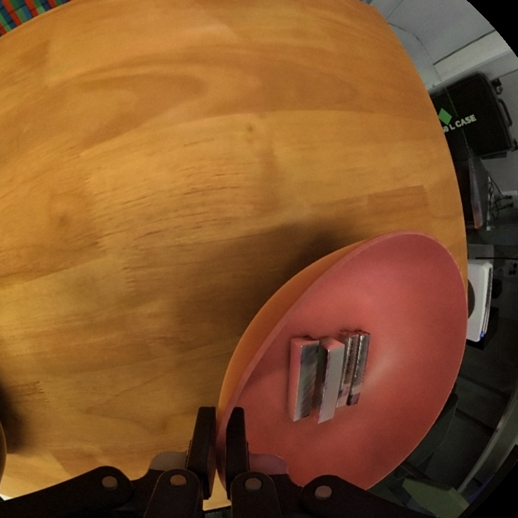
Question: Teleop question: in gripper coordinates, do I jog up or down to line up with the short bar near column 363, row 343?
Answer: up

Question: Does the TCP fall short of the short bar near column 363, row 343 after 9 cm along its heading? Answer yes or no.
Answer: no

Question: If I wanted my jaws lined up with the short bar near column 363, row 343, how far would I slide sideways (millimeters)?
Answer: right by 92 mm

